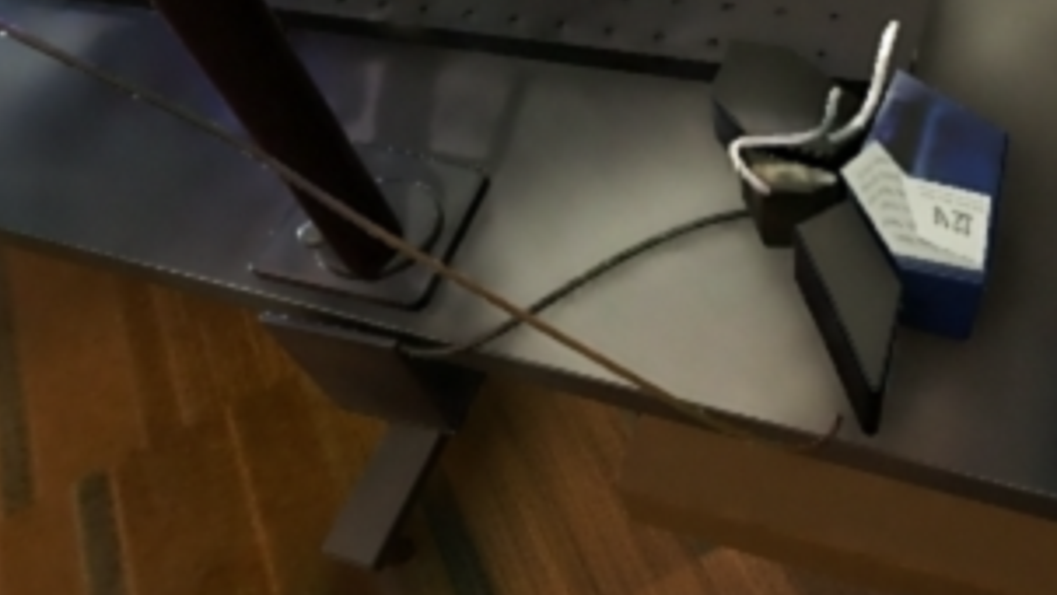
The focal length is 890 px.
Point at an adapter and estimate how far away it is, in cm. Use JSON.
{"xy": [911, 180], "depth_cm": 30.7}
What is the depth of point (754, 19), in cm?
41.0
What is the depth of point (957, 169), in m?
0.310
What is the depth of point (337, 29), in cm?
46.6
